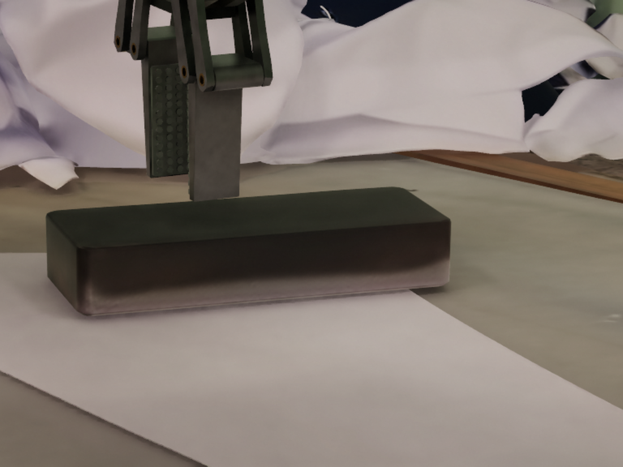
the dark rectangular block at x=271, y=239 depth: 4.4 ft
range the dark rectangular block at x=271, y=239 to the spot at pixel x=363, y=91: 1.1 ft
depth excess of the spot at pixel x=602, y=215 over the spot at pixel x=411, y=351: 0.8 ft
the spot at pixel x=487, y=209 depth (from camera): 5.0 ft
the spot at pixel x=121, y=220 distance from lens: 4.4 ft
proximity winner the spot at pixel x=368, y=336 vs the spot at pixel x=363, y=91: the spot at pixel x=368, y=336
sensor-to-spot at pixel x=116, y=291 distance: 4.3 ft
